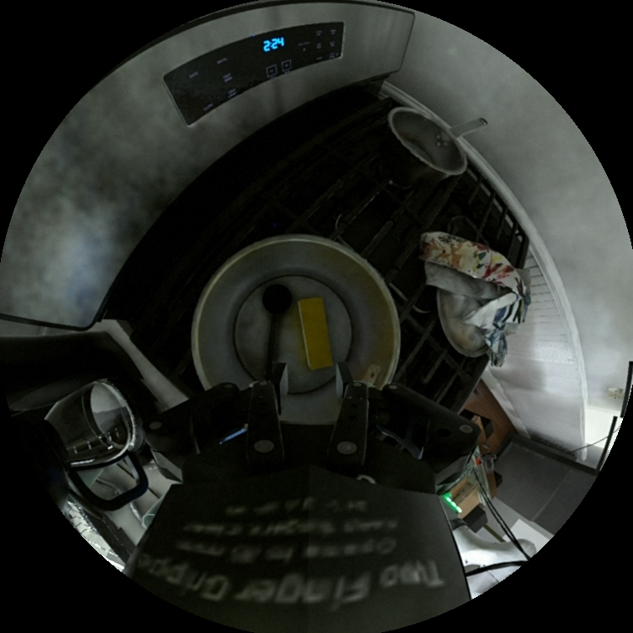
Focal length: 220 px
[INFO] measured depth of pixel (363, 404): 8.6 cm
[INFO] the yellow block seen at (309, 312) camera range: 25.5 cm
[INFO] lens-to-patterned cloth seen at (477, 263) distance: 25.3 cm
